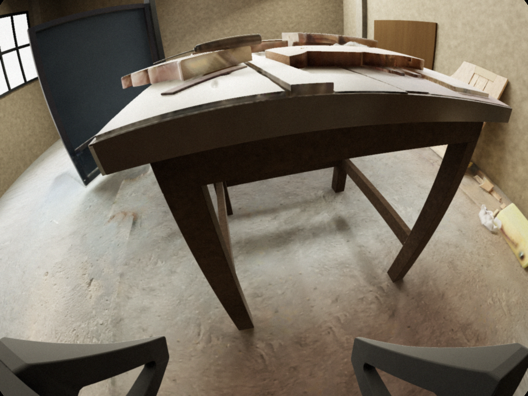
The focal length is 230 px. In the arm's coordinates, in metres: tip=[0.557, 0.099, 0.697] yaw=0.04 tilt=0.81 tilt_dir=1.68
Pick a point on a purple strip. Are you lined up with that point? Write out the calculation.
Purple strip: at (215, 74)
Going straight down, the gripper lands at: (281, 386)
Offset right in the picture ~ -0.069 m
Offset up in the picture ~ 0.347 m
Picture right, in the arm's axes = (cos(yaw), sin(yaw)) = (cos(0.04), sin(0.04)) = (0.999, 0.040)
Picture up, in the arm's axes = (-sin(yaw), cos(yaw)) = (-0.040, 0.999)
Move = offset right * picture right + offset up * picture up = -0.069 * (0.999, 0.040) + 0.347 * (-0.040, 0.999) = (-0.083, 0.344) m
New position = tip + move = (0.557, 0.099) + (-0.083, 0.344) = (0.474, 0.443) m
Distance to move = sqrt((-0.083)**2 + 0.344**2) = 0.354 m
Lined up (within 0.02 m)? 0.354 >= 0.02, so no
